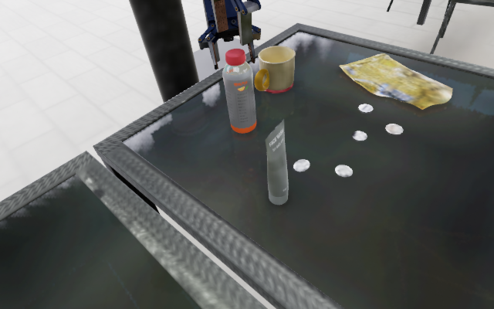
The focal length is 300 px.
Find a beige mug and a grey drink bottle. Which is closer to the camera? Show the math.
Beige mug: pixel (271, 71), depth ≈ 73.2 cm
Grey drink bottle: pixel (245, 121), depth ≈ 63.9 cm
Comparison: 63.9 < 73.2
Answer: grey drink bottle
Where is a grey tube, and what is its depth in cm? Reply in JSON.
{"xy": [279, 153], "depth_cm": 44.3}
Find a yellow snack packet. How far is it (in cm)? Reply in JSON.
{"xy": [385, 79], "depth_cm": 74.8}
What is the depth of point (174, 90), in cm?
109.3
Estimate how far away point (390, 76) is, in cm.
75.5
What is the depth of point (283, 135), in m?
0.446
